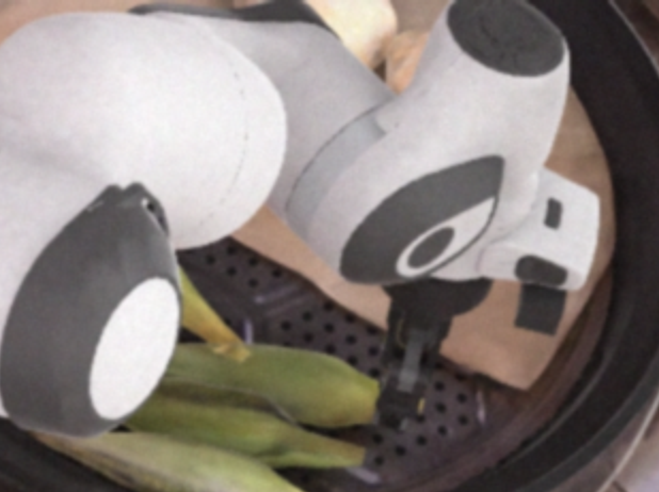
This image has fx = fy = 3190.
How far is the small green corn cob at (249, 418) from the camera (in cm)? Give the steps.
Actual span ≈ 4.3 cm
Opposite edges: (240, 453), (257, 391)
Apparent span = √((257 − 240)² + (453 − 391)²) = 64 px
Distance = focal length × actual span / apparent span = 3190 × 4.3 / 64 = 214.3 cm
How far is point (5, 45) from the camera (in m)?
1.481
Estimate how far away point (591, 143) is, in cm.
223.7
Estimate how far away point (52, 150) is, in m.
1.452
